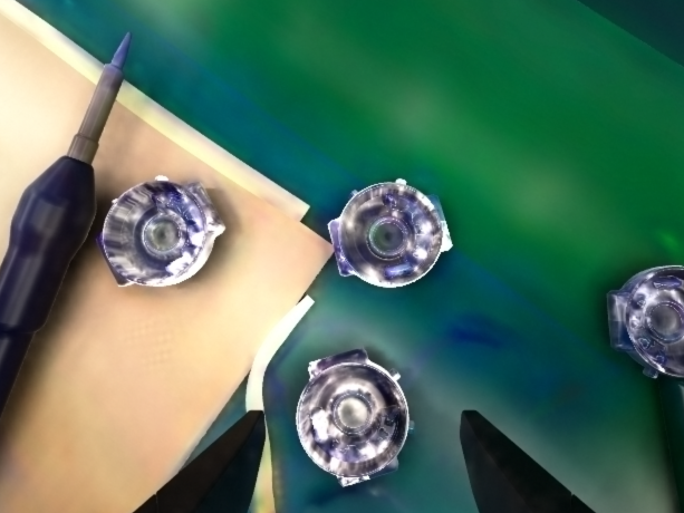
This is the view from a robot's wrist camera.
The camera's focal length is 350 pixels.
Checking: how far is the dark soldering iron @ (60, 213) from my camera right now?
About 5.7 inches
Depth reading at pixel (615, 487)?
About 5.4 inches
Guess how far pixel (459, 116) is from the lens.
About 6.3 inches
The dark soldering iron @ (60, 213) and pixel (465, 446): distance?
About 6.7 inches
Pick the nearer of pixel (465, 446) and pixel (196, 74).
Pixel (465, 446)
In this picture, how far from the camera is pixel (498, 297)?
About 5.9 inches
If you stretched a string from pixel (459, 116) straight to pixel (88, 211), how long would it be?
About 6.6 inches
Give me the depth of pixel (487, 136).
About 6.2 inches
